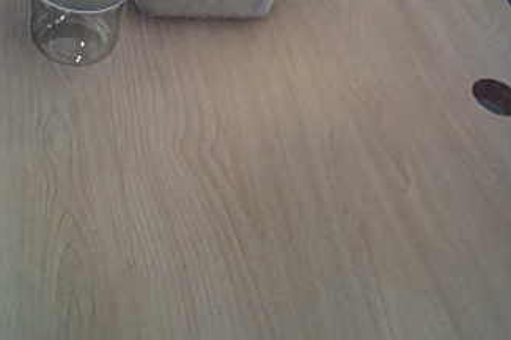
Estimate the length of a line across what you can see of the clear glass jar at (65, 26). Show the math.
Actual span ≈ 7.4 cm
Edge pixels: (28, 22), (119, 34)
Span in pixels = √((119 − 28)² + (34 − 22)²) = 92 px
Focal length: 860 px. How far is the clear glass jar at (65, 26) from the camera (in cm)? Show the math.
Depth = focal length × actual span ÷ span in pixels = 860 × 7.4 ÷ 92 = 69.2 cm
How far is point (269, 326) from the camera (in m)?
0.575
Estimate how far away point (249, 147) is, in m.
0.693
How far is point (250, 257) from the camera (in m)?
0.613
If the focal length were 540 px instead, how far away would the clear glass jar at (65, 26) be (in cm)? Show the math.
Depth = focal length × actual span ÷ span in pixels = 540 × 7.4 ÷ 92 = 43.4 cm
